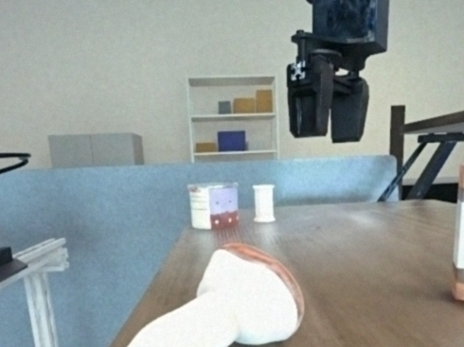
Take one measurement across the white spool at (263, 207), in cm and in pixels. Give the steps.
Actual size ≈ 5.1 cm
Opposite edges: (263, 185), (264, 222)
Size in the image = √((264 − 263)² + (222 − 185)²) = 37 px
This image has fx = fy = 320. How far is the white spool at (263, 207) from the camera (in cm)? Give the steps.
Distance from the camera = focal length × actual size / size in the image = 320 × 5.1 / 37 = 44.1 cm
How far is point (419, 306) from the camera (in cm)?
17.9
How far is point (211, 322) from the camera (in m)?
0.125
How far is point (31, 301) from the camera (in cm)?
42.7
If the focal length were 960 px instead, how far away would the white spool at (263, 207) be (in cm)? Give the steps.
Distance from the camera = focal length × actual size / size in the image = 960 × 5.1 / 37 = 132.3 cm
